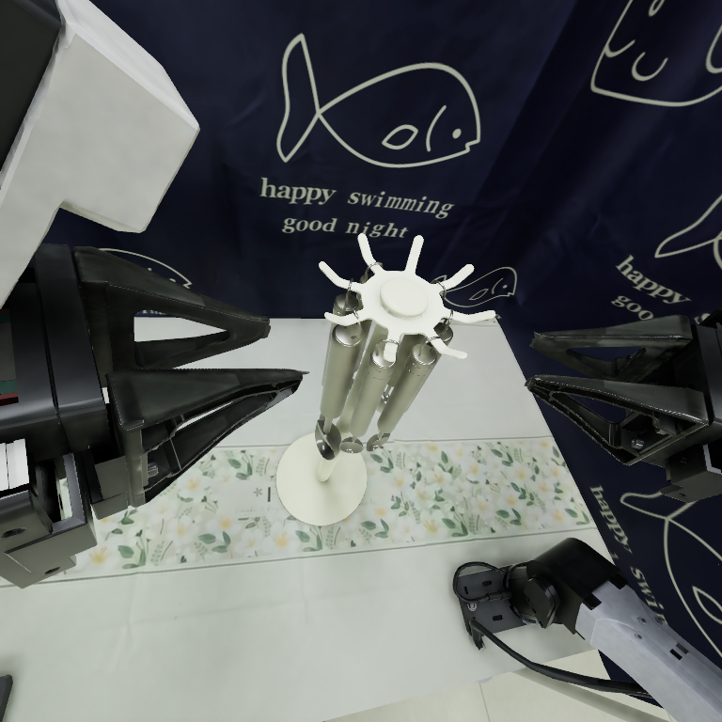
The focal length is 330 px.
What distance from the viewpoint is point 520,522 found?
541 mm

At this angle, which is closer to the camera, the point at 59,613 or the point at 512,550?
the point at 59,613

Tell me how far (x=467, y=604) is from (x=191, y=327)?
64.7 cm

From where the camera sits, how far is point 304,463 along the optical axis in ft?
1.726

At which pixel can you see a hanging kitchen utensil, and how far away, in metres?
[413,375], 0.193 metres

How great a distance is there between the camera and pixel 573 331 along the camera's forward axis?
212 mm

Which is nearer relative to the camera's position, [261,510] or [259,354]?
[261,510]

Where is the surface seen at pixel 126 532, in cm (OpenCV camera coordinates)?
(-31.5, 23.1, 44.0)

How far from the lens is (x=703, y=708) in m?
0.270

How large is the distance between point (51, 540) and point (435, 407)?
59.5 centimetres

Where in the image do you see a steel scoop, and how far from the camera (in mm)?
[348, 345], 188 mm

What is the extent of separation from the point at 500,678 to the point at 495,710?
0.248ft

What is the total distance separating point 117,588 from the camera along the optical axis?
0.408 meters

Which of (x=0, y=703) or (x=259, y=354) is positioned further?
(x=259, y=354)

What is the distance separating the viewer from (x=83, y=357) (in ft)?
0.291

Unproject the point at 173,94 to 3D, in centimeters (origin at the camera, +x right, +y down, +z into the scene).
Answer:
(-3.5, -5.0, 6.1)

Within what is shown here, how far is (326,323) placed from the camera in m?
0.696

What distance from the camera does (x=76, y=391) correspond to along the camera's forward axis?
0.272 ft

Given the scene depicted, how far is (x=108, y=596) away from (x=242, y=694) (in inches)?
7.83
